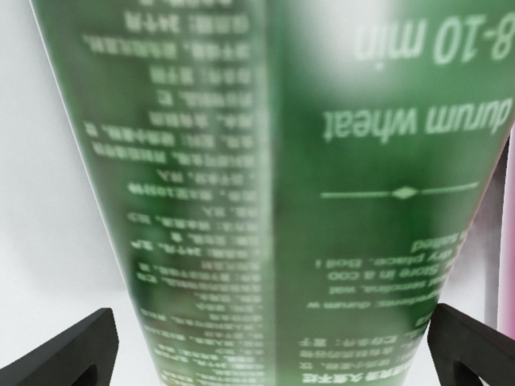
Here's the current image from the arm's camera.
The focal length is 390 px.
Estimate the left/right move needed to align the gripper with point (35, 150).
2.3 inches to the left, roughly.

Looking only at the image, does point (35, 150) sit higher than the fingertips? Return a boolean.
True.

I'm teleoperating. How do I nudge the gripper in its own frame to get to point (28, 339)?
Go 3.5 inches to the left, 1.2 inches down and 0.9 inches forward.

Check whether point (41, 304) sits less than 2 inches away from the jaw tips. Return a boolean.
False

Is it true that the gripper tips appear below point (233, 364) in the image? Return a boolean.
False.

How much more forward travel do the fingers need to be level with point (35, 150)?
Something like 0.2 inches.

